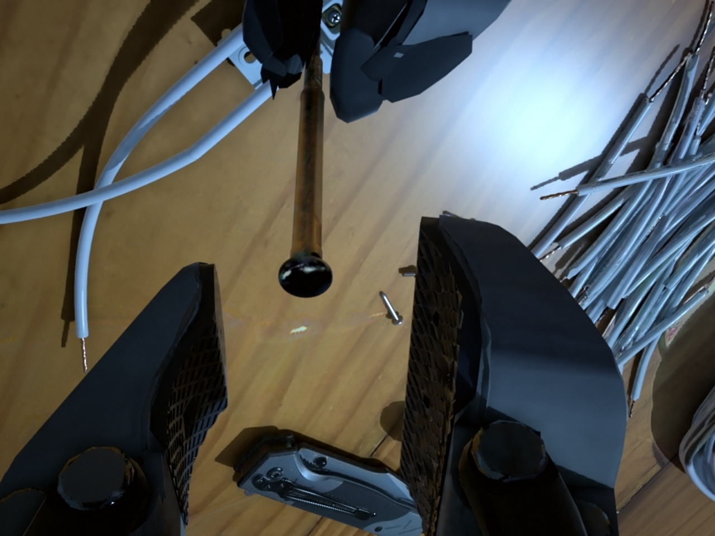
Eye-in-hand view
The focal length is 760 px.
What is the Euclidean distance from the gripper fingertips to the folding knife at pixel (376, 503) (centimetres)?
Answer: approximately 29.2 centimeters
The cut wire at pixel (709, 161) - right of the hand or not? Answer yes or no.
Answer: yes
Should the end effector go left or right so it's aligned with the white wire at pixel (198, 75)?
Answer: left
I need to know whether point (401, 49) is less than 10 centimeters from the hand's fingertips. Answer yes or no.
Answer: yes
Tell me how much farther the gripper must advance to line up with the white wire at pixel (198, 75). (in centimetres)
Answer: approximately 11.1 centimeters
Would a move to the left bring the gripper in line with point (551, 199)? Answer yes or no.
Answer: no
